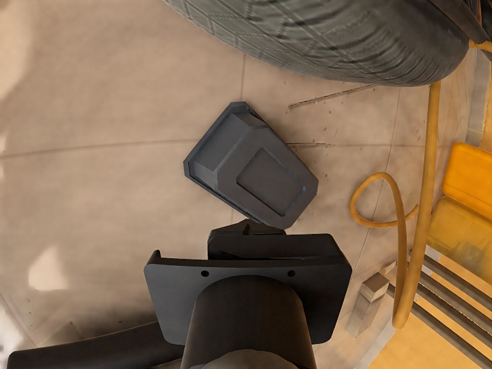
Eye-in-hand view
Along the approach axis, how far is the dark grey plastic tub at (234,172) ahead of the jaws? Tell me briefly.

Something like 8.2 centimeters.

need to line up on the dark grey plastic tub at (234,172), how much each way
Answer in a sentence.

The offset is 1.4 centimeters left and 2.4 centimeters up.

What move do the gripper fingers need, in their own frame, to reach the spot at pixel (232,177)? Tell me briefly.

Approximately 1.6 centimeters left, 1.9 centimeters up and 8.2 centimeters forward.

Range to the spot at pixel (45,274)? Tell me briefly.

Roughly 26.6 centimeters from the viewpoint.

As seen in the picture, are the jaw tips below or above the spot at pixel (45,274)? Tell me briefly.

In the picture, the jaw tips are above the spot at pixel (45,274).

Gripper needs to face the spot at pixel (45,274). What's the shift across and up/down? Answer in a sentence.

I'd say 29.1 centimeters left and 10.6 centimeters down.

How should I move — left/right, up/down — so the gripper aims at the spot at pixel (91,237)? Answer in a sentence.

Shift 20.7 centimeters left and 5.6 centimeters down.

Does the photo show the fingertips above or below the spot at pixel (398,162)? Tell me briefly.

In the photo, the fingertips are below the spot at pixel (398,162).

